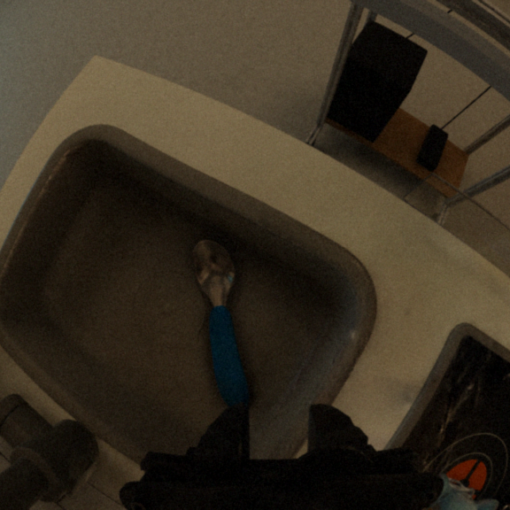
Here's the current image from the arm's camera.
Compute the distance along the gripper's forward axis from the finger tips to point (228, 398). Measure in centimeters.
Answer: 8.8 cm
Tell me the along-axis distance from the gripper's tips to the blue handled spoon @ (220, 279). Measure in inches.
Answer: 3.6 in
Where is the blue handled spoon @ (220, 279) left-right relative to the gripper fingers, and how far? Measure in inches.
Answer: left by 1.6 in
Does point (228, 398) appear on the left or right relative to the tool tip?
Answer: left
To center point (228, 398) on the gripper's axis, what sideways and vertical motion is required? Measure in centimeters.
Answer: left by 3.3 cm, then down by 1.3 cm
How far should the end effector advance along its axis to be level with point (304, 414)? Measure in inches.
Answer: 1.1 in
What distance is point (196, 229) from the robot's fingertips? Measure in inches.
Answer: 6.4 in
